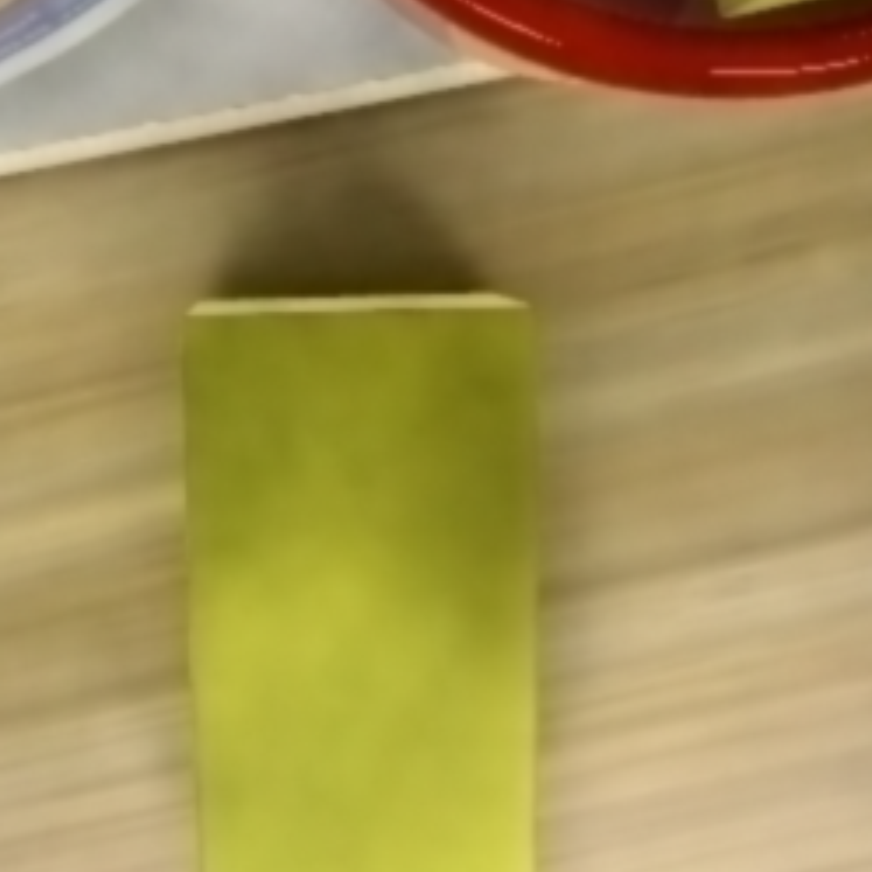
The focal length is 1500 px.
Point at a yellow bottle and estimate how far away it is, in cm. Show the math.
Position in the image: (425, 660)
Edges: (193, 695), (539, 695)
Size in pixels = 539 − 193 = 346 px
Actual size ≈ 4.7 cm
Distance = focal length × actual size / size in pixels = 1500 × 4.7 / 346 = 20.4 cm
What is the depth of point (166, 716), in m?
0.252
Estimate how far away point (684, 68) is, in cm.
12.1
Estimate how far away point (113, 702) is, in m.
0.252
